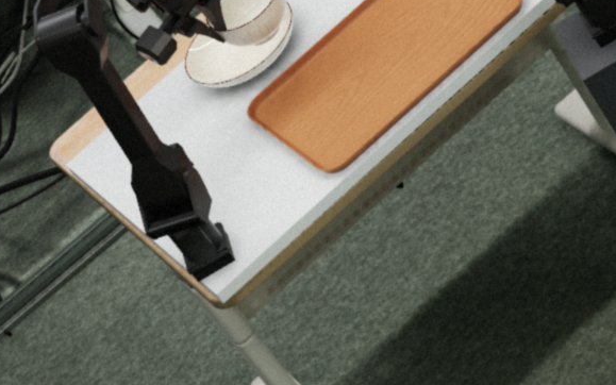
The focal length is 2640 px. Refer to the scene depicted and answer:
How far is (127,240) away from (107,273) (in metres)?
0.079

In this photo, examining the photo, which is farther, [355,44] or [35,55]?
[35,55]

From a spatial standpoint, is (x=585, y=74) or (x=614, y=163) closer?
(x=585, y=74)

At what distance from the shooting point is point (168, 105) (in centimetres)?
387.3

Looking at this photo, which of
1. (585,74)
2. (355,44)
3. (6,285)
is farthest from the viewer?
(6,285)

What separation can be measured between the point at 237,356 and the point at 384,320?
281 millimetres

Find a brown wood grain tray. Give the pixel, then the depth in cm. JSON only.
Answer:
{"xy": [420, 7], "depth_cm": 371.3}

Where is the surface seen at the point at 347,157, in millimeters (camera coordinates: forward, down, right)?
(3560, -47, 53)

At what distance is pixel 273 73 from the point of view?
379.3 cm

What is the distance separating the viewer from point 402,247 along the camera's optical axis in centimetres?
443.2

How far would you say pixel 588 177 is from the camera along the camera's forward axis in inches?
169.98

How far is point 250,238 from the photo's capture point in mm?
3553

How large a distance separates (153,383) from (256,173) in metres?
0.953

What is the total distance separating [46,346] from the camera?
15.551 ft

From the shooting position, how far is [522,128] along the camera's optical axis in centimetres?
449.2

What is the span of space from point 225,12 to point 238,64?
0.305 feet

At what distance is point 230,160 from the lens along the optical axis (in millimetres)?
3701

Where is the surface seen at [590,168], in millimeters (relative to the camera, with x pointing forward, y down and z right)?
(4330, -39, 464)
